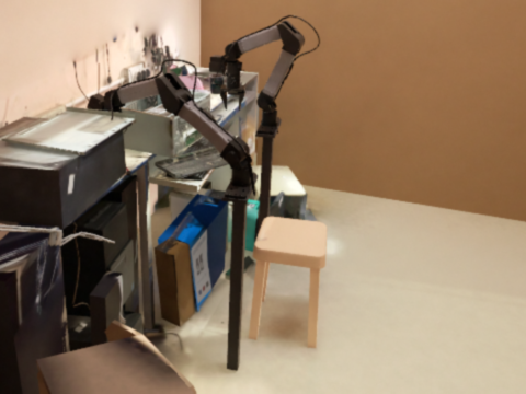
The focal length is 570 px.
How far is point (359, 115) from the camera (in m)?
3.415
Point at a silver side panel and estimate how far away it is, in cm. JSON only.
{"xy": [70, 132], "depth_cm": 179.8}
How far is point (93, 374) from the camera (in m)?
1.426
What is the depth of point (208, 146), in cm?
241.1
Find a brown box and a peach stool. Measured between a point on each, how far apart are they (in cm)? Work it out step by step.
Brown box: pixel (167, 256), depth ≈ 232.0 cm
Peach stool: pixel (275, 232), depth ≈ 230.3 cm
Difference in the image plane ≈ 45.3 cm
Depth difference = 232.0 - 230.3 = 1.7 cm
Distance = sqrt(difference in the image plane^2 + depth difference^2) = sqrt(45.3^2 + 1.7^2) = 45.3 cm
